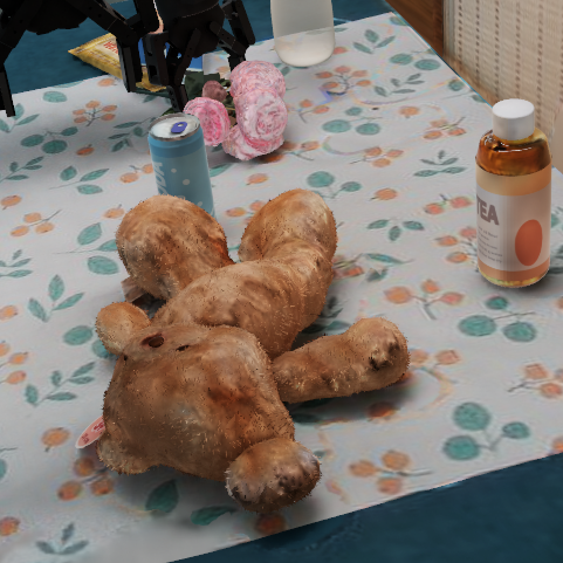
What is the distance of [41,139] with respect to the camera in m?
1.55

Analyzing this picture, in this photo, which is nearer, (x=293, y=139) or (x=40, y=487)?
(x=40, y=487)

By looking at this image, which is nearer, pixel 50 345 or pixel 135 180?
pixel 50 345

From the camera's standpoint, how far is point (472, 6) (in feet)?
6.92

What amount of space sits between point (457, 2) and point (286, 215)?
1165 millimetres

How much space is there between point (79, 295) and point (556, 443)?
509 millimetres

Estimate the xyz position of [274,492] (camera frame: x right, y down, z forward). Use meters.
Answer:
(-0.005, 0.158, 0.927)

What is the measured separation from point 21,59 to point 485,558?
113.4 centimetres

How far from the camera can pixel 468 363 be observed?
1.09 meters

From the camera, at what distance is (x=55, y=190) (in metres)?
1.44

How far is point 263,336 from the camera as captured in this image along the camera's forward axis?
3.425ft

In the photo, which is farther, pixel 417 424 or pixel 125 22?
pixel 417 424

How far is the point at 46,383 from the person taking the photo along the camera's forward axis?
113.7cm

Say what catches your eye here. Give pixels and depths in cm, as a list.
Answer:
- brown tea bottle (509,231): 113.7 cm
- translucent glass container (307,4): 158.9 cm
- brown teddy bear (226,337): 98.5 cm
- pink flower bouquet (269,110): 142.0 cm

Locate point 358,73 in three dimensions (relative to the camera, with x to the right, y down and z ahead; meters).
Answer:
(0.100, -0.270, 1.607)

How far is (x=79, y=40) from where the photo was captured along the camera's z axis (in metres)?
1.80

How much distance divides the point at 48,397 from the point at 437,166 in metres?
0.52

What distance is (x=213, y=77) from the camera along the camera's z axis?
1.52 meters
